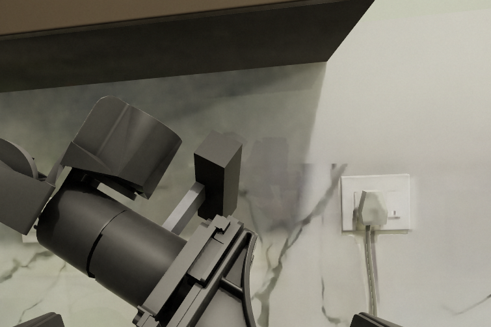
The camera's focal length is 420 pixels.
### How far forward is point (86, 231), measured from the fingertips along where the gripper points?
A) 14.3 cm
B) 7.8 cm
A)

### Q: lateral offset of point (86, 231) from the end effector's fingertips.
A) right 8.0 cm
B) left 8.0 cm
B)

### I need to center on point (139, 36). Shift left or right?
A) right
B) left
B)

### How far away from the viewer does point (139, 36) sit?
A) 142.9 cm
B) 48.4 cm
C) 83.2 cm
B)

